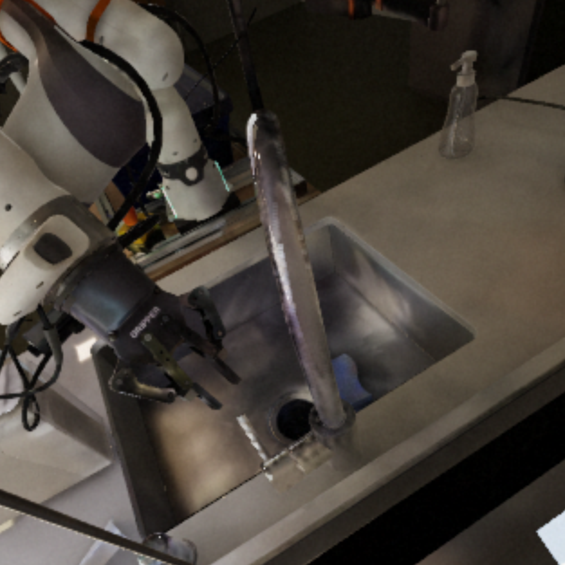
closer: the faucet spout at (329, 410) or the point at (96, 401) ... The faucet spout at (329, 410)
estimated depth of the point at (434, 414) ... 50 cm
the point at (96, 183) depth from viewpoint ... 41 cm
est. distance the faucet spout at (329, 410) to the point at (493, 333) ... 34 cm
